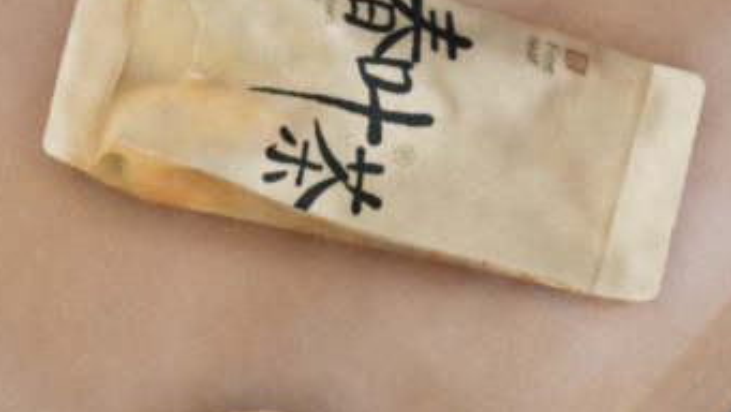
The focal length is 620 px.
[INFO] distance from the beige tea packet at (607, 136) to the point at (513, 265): 3.5 centimeters
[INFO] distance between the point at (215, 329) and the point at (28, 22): 8.6 centimeters
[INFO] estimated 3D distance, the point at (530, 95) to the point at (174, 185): 7.4 centimeters
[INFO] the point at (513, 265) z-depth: 13.8 centimeters
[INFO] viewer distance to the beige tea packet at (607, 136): 15.0 centimeters
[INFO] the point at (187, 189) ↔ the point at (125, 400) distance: 4.9 centimeters
